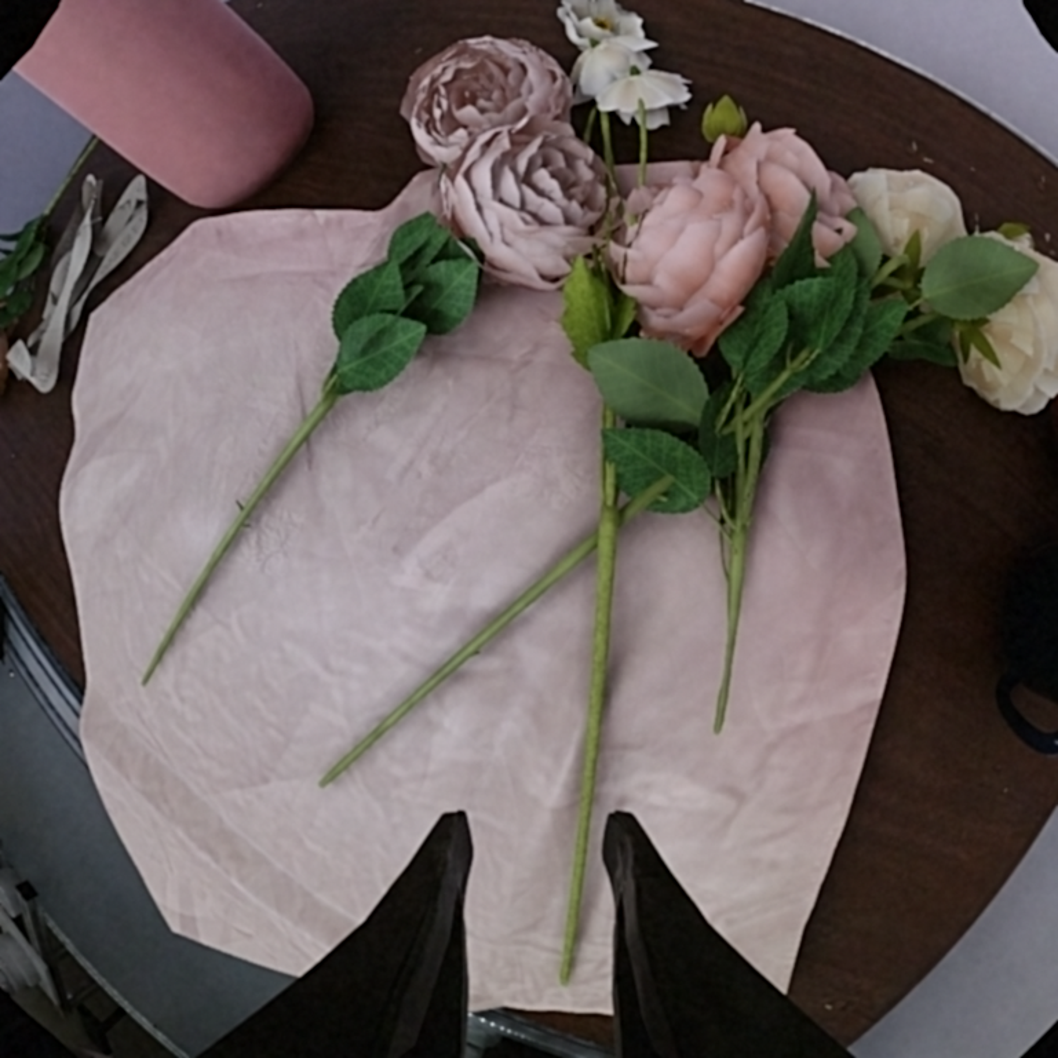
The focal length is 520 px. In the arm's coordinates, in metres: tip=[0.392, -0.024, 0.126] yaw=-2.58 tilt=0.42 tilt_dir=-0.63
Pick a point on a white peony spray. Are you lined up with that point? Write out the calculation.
White peony spray: at (774, 347)
Going straight down, the gripper lands at: (592, 665)
Error right in the picture ≈ 0.077 m
Error up in the picture ≈ 0.124 m
Picture right, in the arm's axes = (cos(yaw), sin(yaw)) = (cos(-2.58), sin(-2.58)) = (-0.846, -0.533)
Picture up, in the arm's axes = (-sin(yaw), cos(yaw)) = (0.533, -0.846)
Move = error right × picture right + error up × picture up = 0.077 × (-0.846, -0.533) + 0.124 × (0.533, -0.846) = (0.001, -0.146) m
Goal = tip + move = (0.392, -0.024) + (0.001, -0.146) = (0.393, -0.170) m
Distance to move = √(0.001² + (-0.146)²) = 0.146 m
Lined up (within 0.02 m)? 0.146 ≥ 0.02, so no
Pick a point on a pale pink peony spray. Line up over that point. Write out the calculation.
Pale pink peony spray: at (507, 174)
Going straight down, the gripper lands at: (592, 665)
Error right in the picture ≈ -0.022 m
Error up in the picture ≈ 0.206 m
Picture right, in the arm's axes = (cos(yaw), sin(yaw)) = (cos(-2.58), sin(-2.58)) = (-0.846, -0.533)
Picture up, in the arm's axes = (-sin(yaw), cos(yaw)) = (0.533, -0.846)
Move = error right × picture right + error up × picture up = -0.022 × (-0.846, -0.533) + 0.206 × (0.533, -0.846) = (0.128, -0.163) m
Goal = tip + move = (0.392, -0.024) + (0.128, -0.163) = (0.520, -0.187) m
Distance to move = √(0.128² + (-0.163)²) = 0.207 m
Lined up already (within 0.02 m)? 0.207 ≥ 0.02, so no
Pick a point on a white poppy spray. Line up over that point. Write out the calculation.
White poppy spray: at (637, 94)
Going straight down, the gripper lands at: (592, 665)
Error right in the picture ≈ 0.041 m
Error up in the picture ≈ 0.283 m
Picture right, in the arm's axes = (cos(yaw), sin(yaw)) = (cos(-2.58), sin(-2.58)) = (-0.846, -0.533)
Picture up, in the arm's axes = (-sin(yaw), cos(yaw)) = (0.533, -0.846)
Move = error right × picture right + error up × picture up = 0.041 × (-0.846, -0.533) + 0.283 × (0.533, -0.846) = (0.116, -0.261) m
Goal = tip + move = (0.392, -0.024) + (0.116, -0.261) = (0.508, -0.285) m
Distance to move = √(0.116² + (-0.261)²) = 0.286 m
Lined up already (within 0.02 m)? 0.286 ≥ 0.02, so no
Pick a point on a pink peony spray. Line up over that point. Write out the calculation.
Pink peony spray: at (695, 263)
Going straight down, the gripper lands at: (592, 665)
Error right in the picture ≈ 0.049 m
Error up in the picture ≈ 0.156 m
Picture right, in the arm's axes = (cos(yaw), sin(yaw)) = (cos(-2.58), sin(-2.58)) = (-0.846, -0.533)
Picture up, in the arm's axes = (-sin(yaw), cos(yaw)) = (0.533, -0.846)
Move = error right × picture right + error up × picture up = 0.049 × (-0.846, -0.533) + 0.156 × (0.533, -0.846) = (0.042, -0.158) m
Goal = tip + move = (0.392, -0.024) + (0.042, -0.158) = (0.434, -0.182) m
Distance to move = √(0.042² + (-0.158)²) = 0.163 m
Lined up already (within 0.02 m)? 0.163 ≥ 0.02, so no
